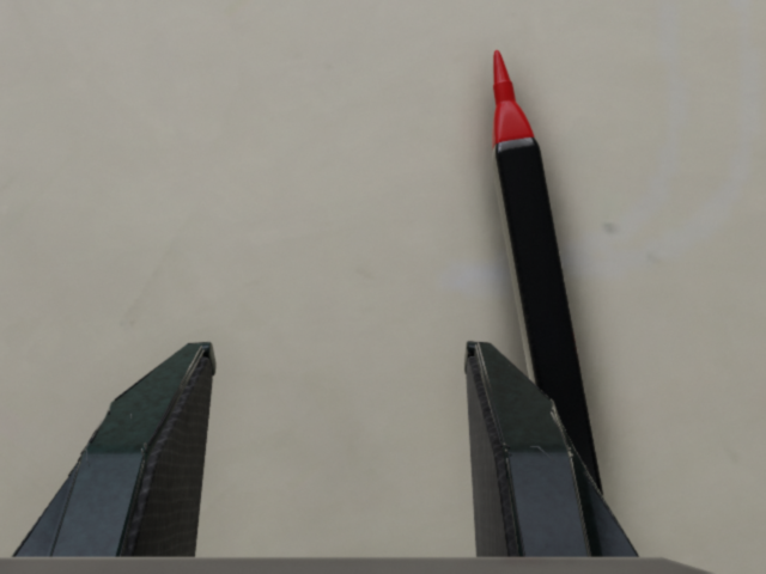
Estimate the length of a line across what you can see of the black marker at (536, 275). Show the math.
Actual size ≈ 1.1 cm
Edge pixels: (512, 280), (562, 271)
Apparent size = √((562 − 512)² + (280 − 271)²) = 51 px
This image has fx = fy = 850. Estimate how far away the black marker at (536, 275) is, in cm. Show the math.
Depth = focal length × actual size / apparent size = 850 × 1.1 / 51 = 18.3 cm
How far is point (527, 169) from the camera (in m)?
0.180
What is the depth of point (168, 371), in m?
0.114
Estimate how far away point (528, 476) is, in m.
0.093
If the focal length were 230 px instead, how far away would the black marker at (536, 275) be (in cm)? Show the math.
Depth = focal length × actual size / apparent size = 230 × 1.1 / 51 = 5.0 cm
